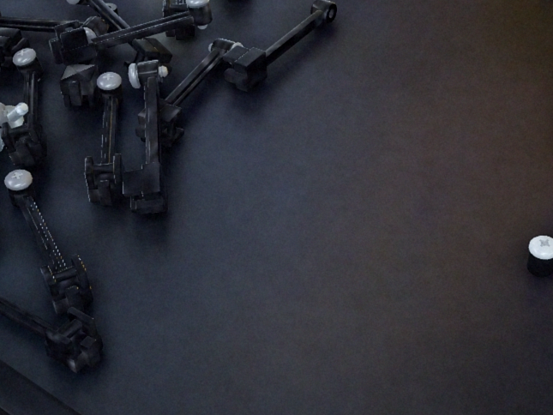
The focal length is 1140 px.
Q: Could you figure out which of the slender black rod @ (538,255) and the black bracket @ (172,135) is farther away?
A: black bracket
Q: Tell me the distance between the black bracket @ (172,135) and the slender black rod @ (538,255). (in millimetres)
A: 110
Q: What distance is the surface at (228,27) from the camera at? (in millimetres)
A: 367
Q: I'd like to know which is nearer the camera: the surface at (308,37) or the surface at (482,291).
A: surface at (482,291)
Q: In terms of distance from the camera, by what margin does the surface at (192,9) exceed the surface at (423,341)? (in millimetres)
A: 80
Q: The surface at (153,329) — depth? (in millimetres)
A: 274
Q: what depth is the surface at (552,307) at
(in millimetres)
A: 274
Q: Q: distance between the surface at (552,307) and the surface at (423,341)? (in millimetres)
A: 33
